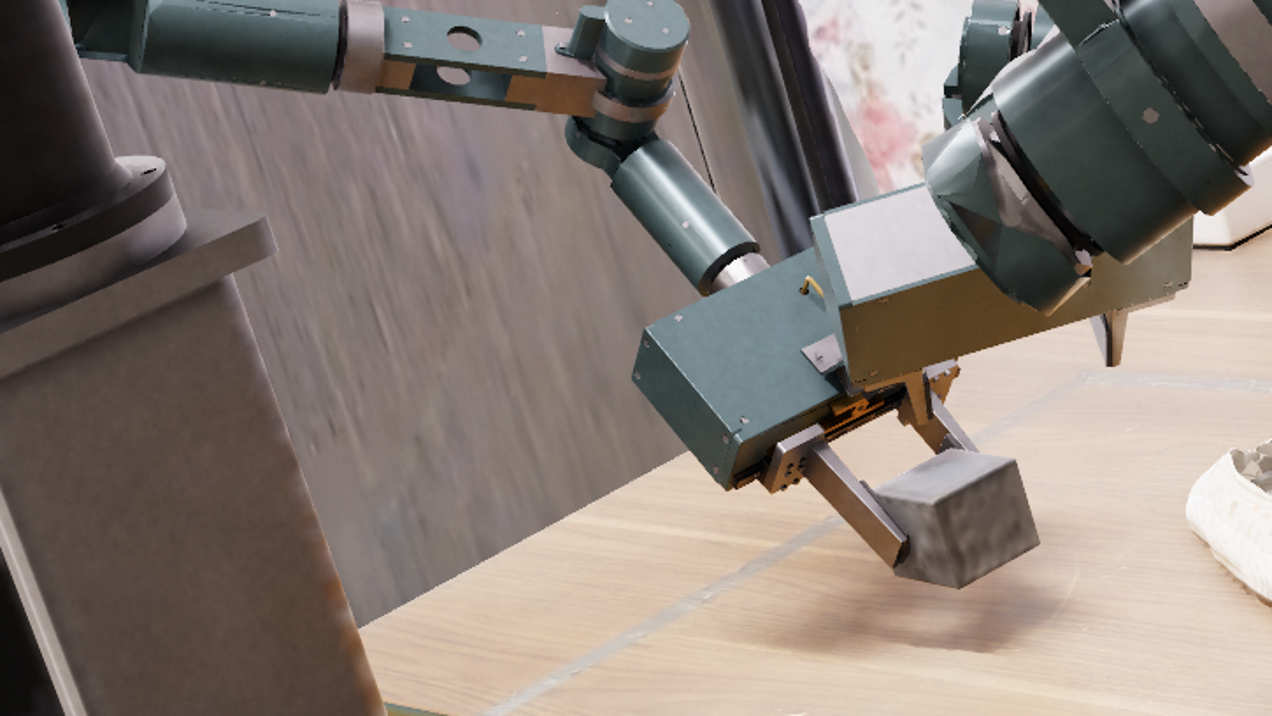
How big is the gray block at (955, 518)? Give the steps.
Actual size ≈ 6.2 cm
Edges: (908, 532), (1028, 497)
Apparent size = sqrt((1028 - 908)^2 + (532 - 497)^2) = 125 px
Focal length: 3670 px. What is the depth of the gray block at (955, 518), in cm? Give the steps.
Distance from the camera = focal length * actual size / apparent size = 3670 * 6.2 / 125 = 182.0 cm
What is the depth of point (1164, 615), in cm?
180.5
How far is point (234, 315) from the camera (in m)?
1.360
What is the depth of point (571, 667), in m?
1.970
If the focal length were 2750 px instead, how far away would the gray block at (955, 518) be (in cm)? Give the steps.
Distance from the camera = focal length * actual size / apparent size = 2750 * 6.2 / 125 = 136.4 cm
